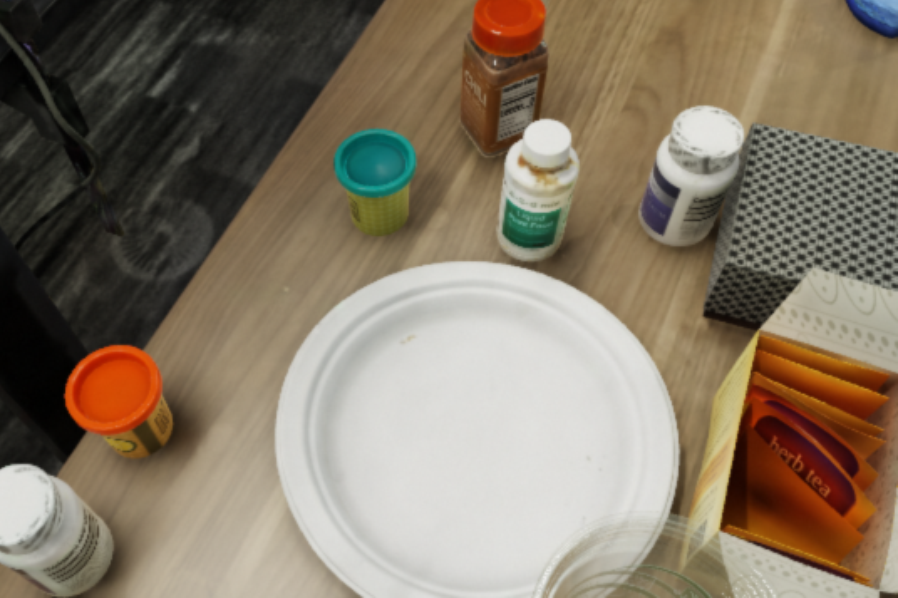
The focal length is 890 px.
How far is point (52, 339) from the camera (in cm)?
92.4
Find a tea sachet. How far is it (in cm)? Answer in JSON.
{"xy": [863, 441], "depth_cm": 41.8}
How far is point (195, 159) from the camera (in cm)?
205.2
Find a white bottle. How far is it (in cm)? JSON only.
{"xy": [523, 191], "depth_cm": 51.1}
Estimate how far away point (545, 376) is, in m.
0.523
